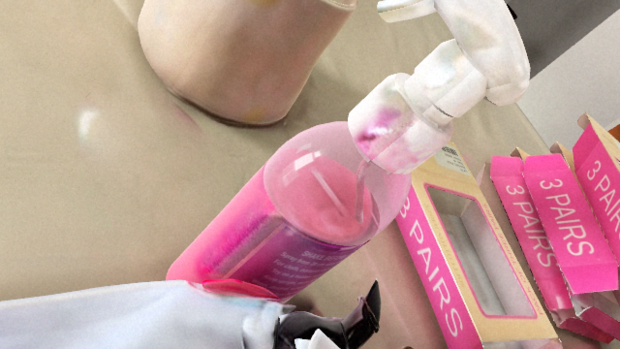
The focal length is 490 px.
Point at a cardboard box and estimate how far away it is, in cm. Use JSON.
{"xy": [591, 254], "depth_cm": 43.4}
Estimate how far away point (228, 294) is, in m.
0.167
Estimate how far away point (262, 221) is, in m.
0.164
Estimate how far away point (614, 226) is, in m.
0.436
